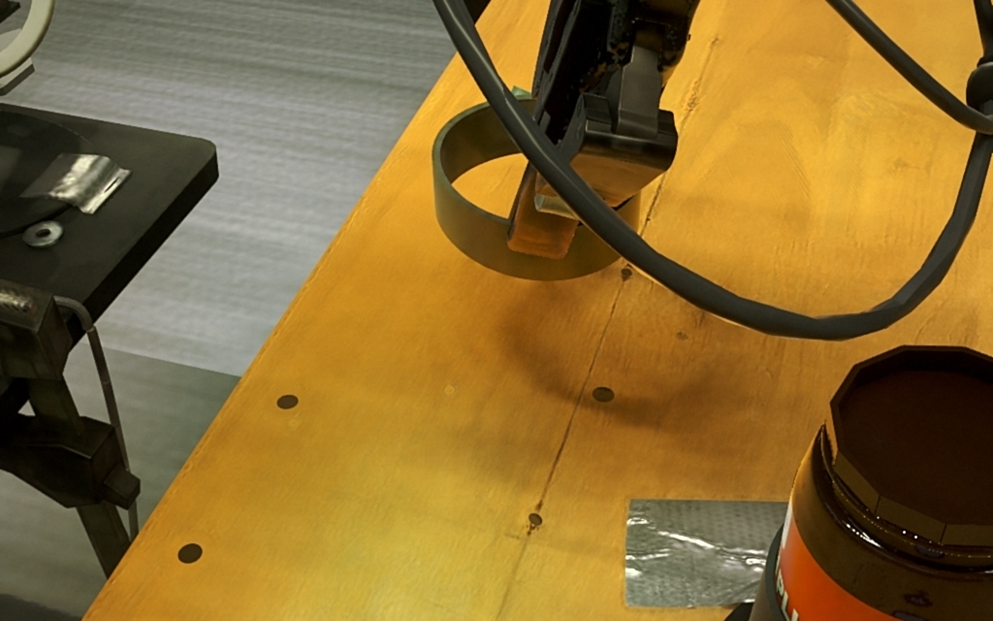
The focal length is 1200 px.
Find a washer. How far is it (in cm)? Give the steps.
Position in the image: (33, 240)
Opposite edges: (23, 241), (63, 227)
Size in the image = √((63 - 23)² + (241 - 227)²) = 42 px
Actual size ≈ 2.1 cm
Depth = focal length · actual size / size in the image = 1200 · 2.1 / 42 = 60.0 cm
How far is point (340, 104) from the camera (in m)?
2.264
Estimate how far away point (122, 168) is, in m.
0.655
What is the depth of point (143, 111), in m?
2.279
